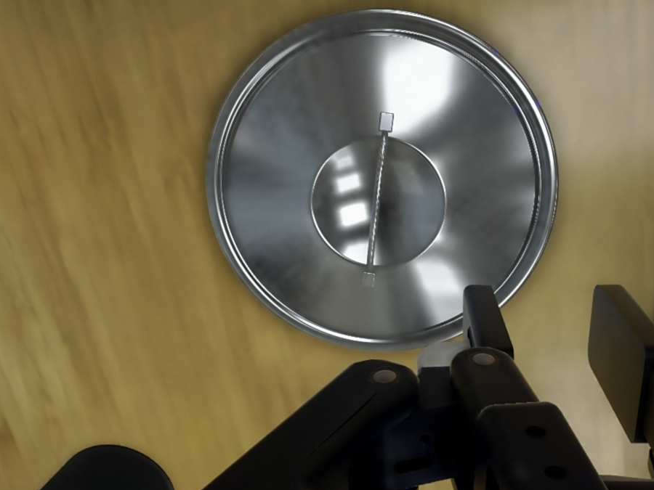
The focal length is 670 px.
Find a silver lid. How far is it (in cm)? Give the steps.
Location: (402, 105)
Endpoints: (236, 274), (527, 83)
Size in pixels = √((527 - 236)² + (274 - 83)²) = 348 px
True size ≈ 12.0 cm
Depth = focal length · true size / size in pixels = 670 · 12.0 / 348 = 23.1 cm
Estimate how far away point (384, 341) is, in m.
0.25
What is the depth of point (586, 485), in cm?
8.3
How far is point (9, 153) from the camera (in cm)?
24.1
